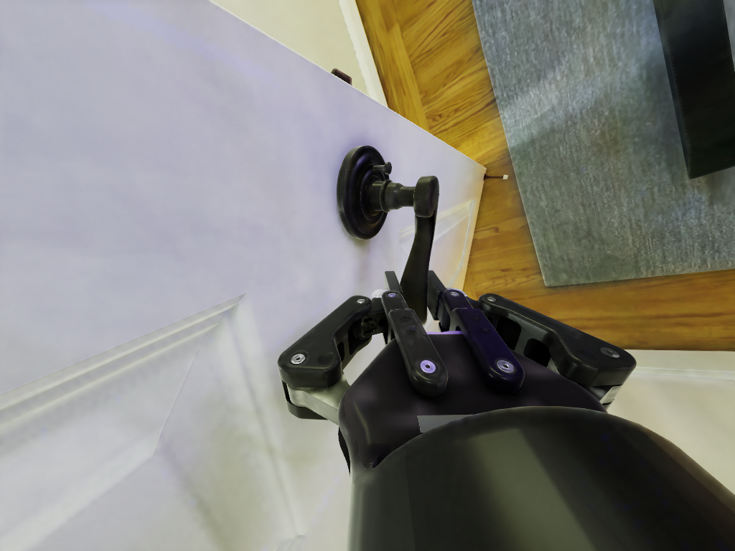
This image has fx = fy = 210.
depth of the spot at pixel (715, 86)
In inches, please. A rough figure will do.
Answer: 20 inches
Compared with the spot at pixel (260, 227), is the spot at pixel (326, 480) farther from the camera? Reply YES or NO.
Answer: YES
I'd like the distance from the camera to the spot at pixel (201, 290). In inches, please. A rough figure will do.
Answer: 3 inches
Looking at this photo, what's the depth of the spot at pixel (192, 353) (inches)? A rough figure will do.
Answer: 4 inches
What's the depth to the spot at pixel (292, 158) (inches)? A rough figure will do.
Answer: 4 inches
